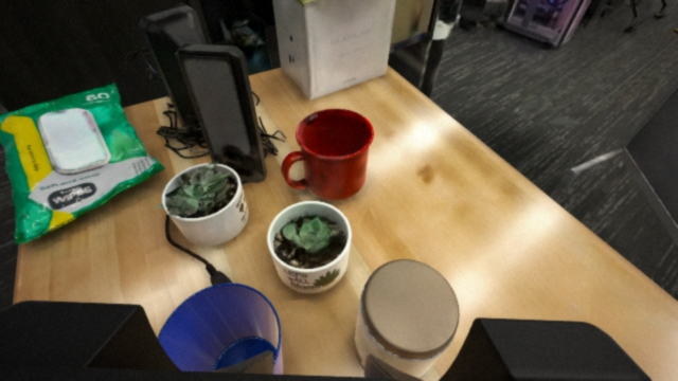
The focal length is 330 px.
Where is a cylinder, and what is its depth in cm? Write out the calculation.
Pixel: (420, 320)
Edges: (359, 309), (457, 327)
Span in the image = √((457 - 359)² + (327 - 309)²) = 100 px
True span ≈ 6.7 cm
Distance = focal length × true span / span in the image = 330 × 6.7 / 100 = 22.1 cm
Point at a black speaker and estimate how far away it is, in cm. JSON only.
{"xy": [227, 106], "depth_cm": 35.0}
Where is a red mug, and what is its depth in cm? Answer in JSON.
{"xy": [326, 161], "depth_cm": 35.7}
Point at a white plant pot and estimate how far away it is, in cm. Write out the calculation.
Pixel: (309, 265)
Edges: (309, 201), (309, 293)
Span in the image = 293 - 201 = 92 px
True span ≈ 9.2 cm
Distance = focal length × true span / span in the image = 330 × 9.2 / 92 = 33.0 cm
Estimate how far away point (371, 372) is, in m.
0.13
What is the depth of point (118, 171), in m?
0.42
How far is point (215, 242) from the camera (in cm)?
36.2
